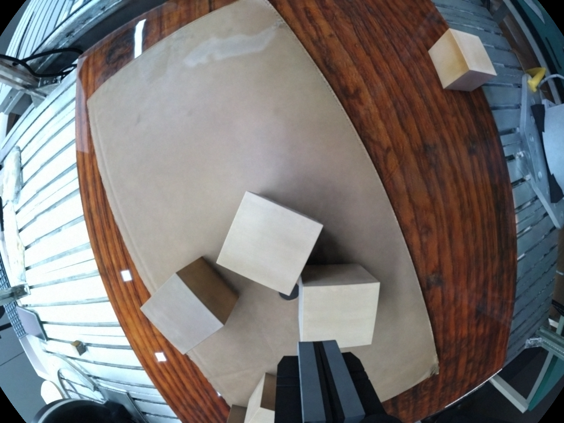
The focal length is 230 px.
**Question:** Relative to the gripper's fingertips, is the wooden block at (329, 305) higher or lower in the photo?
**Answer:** higher

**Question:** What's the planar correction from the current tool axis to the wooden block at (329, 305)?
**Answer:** 2.4 centimetres to the right / 2.2 centimetres down

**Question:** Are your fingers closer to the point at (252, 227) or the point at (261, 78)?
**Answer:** the point at (252, 227)

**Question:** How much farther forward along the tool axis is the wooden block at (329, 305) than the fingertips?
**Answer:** 9.3 centimetres

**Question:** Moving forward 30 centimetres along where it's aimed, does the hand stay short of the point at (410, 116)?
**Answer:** no

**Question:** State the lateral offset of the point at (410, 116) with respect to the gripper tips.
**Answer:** 13.5 centimetres to the right

